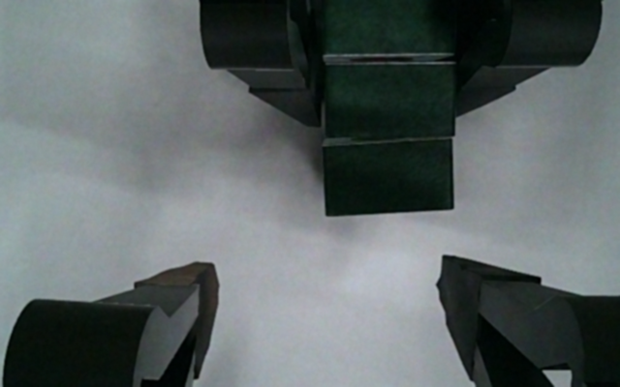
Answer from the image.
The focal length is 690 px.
Along the viewing direction, how far away is the sushi slice @ (387, 167)? A rough figure will do. Say it as you would aloud. -> nineteen centimetres
How far is it from the sushi slice @ (387, 167) over to point (574, 54)? A rough figure will do. Say it as you would aloud. -> six centimetres
Point (574, 54) is less than 9 centimetres from camera, true? -> no
